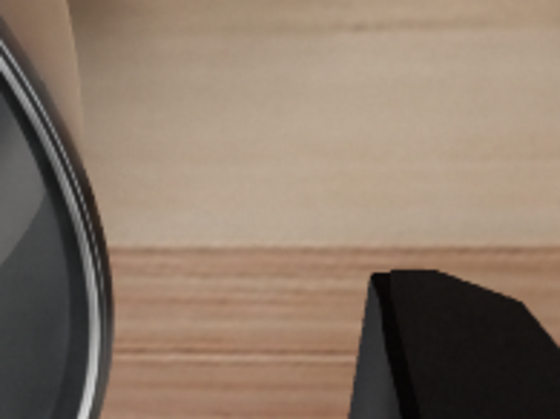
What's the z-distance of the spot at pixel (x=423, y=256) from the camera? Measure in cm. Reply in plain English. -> Its depth is about 20.0 cm.
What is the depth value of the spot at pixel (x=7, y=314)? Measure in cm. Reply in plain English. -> It's roughly 17.9 cm from the lens.
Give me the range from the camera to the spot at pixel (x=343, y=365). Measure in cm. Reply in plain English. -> Approximately 21.2 cm.
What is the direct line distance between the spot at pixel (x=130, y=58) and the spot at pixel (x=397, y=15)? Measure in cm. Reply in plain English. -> Estimated: 2.7 cm.
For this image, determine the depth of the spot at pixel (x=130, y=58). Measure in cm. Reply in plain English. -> About 18.4 cm from the camera.
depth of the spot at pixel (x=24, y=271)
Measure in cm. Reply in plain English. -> Depth: 17.8 cm.
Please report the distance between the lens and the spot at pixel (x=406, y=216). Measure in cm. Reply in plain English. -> Maybe 19.6 cm.
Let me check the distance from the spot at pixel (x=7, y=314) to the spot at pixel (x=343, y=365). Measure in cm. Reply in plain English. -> I'd say 4.8 cm.
